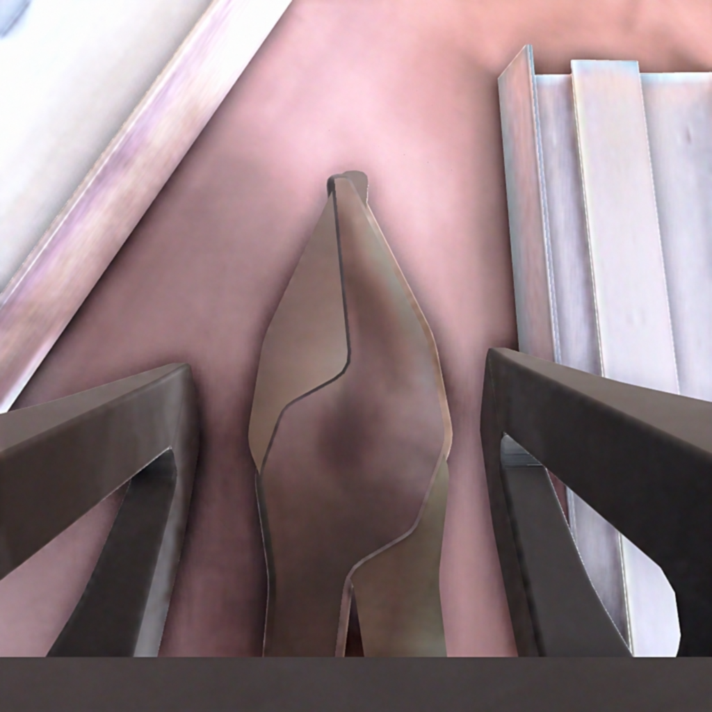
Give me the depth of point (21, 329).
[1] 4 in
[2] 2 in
[1]
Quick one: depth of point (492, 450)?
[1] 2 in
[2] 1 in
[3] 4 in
[3]
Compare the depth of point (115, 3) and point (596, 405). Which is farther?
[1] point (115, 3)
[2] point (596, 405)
[1]
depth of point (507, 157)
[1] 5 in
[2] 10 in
[1]
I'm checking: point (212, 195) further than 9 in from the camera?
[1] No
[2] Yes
[1]
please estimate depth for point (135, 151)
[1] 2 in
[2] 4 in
[2]
